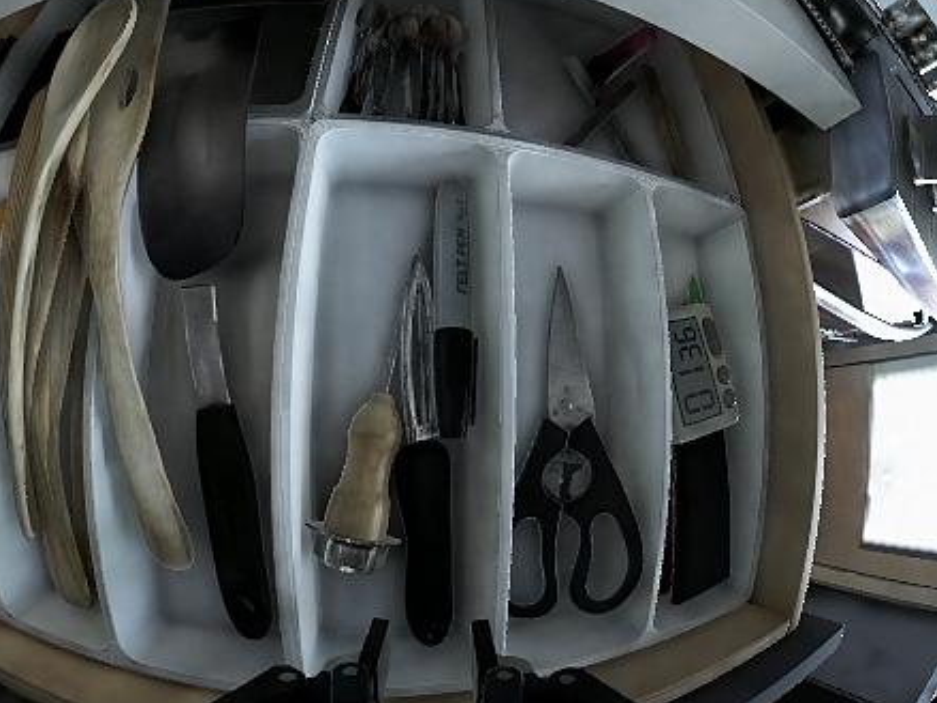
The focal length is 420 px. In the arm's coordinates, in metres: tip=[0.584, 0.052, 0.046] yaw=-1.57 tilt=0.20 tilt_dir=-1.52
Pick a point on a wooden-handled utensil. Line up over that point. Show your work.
Wooden-handled utensil: at (353, 548)
Spot straight below the gripper: (415, 598)
Gap right in the image ≈ -0.030 m
Gap up in the image ≈ 0.034 m
Image right, in the arm's axes = (cos(yaw), sin(yaw)) = (cos(-1.57), sin(-1.57)) = (0.001, -1.000)
Image up, in the arm's axes = (-sin(yaw), cos(yaw)) = (1.000, 0.001)
Move = gap right × image right + gap up × image up = -0.030 × (0.001, -1.000) + 0.034 × (1.000, 0.001) = (0.034, 0.030) m
New position = tip + move = (0.584, 0.052) + (0.034, 0.030) = (0.618, 0.082) m
Distance to move = √(0.034² + 0.030²) = 0.045 m
Lined up to begin with (within 0.02 m)? 0.045 ≥ 0.02, so no
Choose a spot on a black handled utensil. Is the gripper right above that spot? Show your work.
Black handled utensil: at (434, 582)
Spot straight below the gripper: (415, 598)
Gap right in the image ≈ 0.009 m
Gap up in the image ≈ 0.009 m
Image right, in the arm's axes = (cos(yaw), sin(yaw)) = (cos(-1.57), sin(-1.57)) = (0.001, -1.000)
Image up, in the arm's axes = (-sin(yaw), cos(yaw)) = (1.000, 0.001)
Move = gap right × image right + gap up × image up = 0.009 × (0.001, -1.000) + 0.009 × (1.000, 0.001) = (0.009, -0.009) m
New position = tip + move = (0.584, 0.052) + (0.009, -0.009) = (0.593, 0.043) m
Distance to move = √(0.009² + (-0.009)²) = 0.013 m
Lined up (within 0.02 m)? 0.013 < 0.02, so yes
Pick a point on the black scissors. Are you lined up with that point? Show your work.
Black scissors: at (581, 505)
Spot straight below the gripper: (415, 598)
Gap right in the image ≈ 0.088 m
Gap up in the image ≈ 0.043 m
Image right, in the arm's axes = (cos(yaw), sin(yaw)) = (cos(-1.57), sin(-1.57)) = (0.001, -1.000)
Image up, in the arm's axes = (-sin(yaw), cos(yaw)) = (1.000, 0.001)
Move = gap right × image right + gap up × image up = 0.088 × (0.001, -1.000) + 0.043 × (1.000, 0.001) = (0.043, -0.088) m
New position = tip + move = (0.584, 0.052) + (0.043, -0.088) = (0.627, -0.036) m
Distance to move = √(0.043² + (-0.088)²) = 0.098 m
Lined up (within 0.02 m)? 0.098 ≥ 0.02, so no
